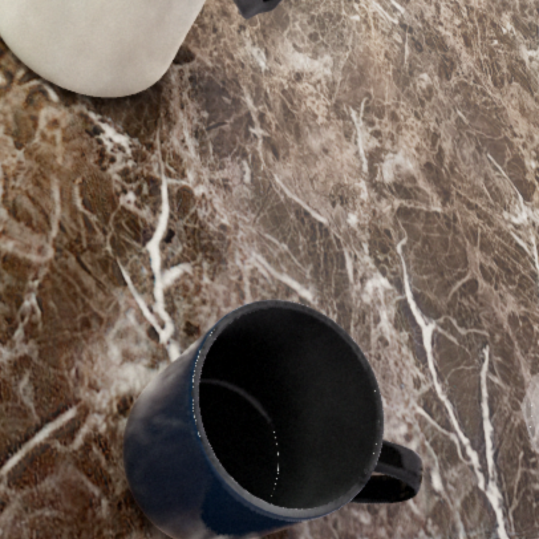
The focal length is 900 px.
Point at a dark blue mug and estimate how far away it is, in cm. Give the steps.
Pixel: (227, 469)
Edge pixels: (122, 456), (379, 388)
Size in the image = sqrt((379 - 122)^2 + (456 - 388)^2) = 266 px
Actual size ≈ 11.3 cm
Depth = focal length * actual size / size in the image = 900 * 11.3 / 266 = 38.2 cm
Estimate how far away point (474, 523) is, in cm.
49.2
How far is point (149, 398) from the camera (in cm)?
37.7
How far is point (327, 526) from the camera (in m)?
0.441
